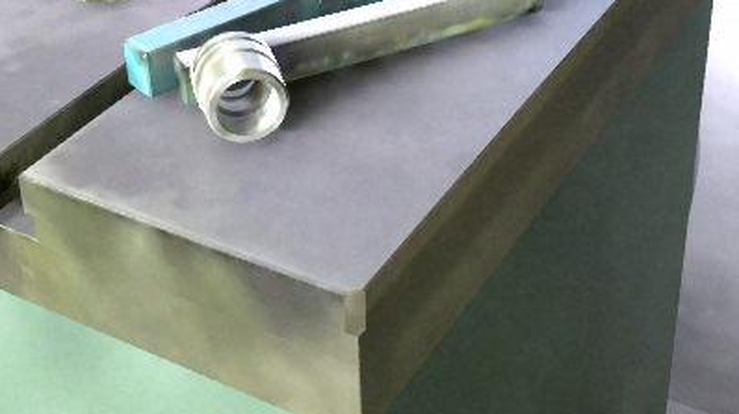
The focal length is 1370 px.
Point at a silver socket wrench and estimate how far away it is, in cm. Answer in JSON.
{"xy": [309, 56], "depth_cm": 63.8}
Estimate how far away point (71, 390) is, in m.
0.680
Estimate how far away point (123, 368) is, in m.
0.646
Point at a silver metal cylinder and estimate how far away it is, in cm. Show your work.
Position in the image: (242, 49)
Edges: (215, 37), (264, 136)
Apparent size = √((264 − 215)² + (136 − 37)²) = 110 px
Physical size ≈ 5.0 cm
Depth = focal length × physical size ÷ apparent size = 1370 × 5.0 ÷ 110 = 62.3 cm
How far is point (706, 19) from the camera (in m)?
0.950
